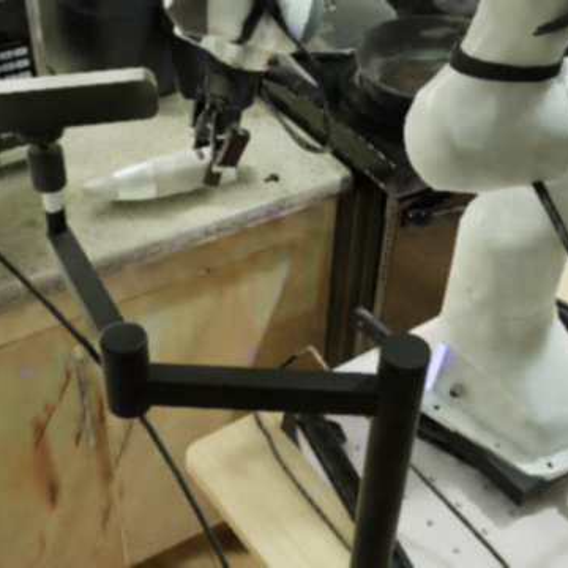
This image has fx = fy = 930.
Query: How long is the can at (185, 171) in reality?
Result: 0.17 metres.
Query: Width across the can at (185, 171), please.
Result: 0.05 metres.
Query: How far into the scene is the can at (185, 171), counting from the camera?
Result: 1.26 metres.
